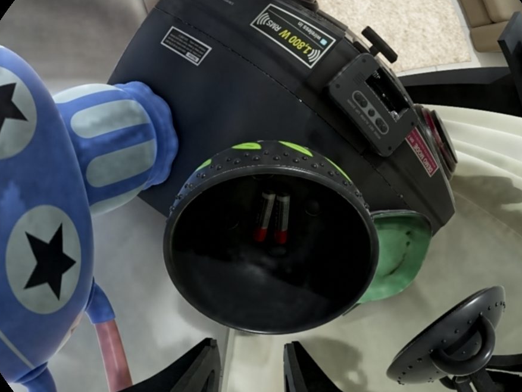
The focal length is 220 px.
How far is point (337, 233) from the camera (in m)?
0.171
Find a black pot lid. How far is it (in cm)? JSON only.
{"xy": [479, 319], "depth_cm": 7.2}
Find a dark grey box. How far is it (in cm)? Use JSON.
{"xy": [359, 107], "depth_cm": 16.9}
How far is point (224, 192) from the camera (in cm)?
17.3
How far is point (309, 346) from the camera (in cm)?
27.9
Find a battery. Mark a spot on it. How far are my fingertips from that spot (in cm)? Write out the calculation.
Where the fingertips would meet: pixel (251, 350), depth ~ 7.0 cm
Battery: pixel (263, 225), depth ~ 17.5 cm
Ahead = object depth - fingertip depth = 17.5 - 7.0 = 10.5 cm
Right of the fingertips ~ 0.3 cm
Down from the fingertips ~ -3.6 cm
Straight-line distance = sqrt(ahead**2 + right**2 + down**2) = sqrt(10.5**2 + 0.3**2 + (-3.6)**2) = 11.1 cm
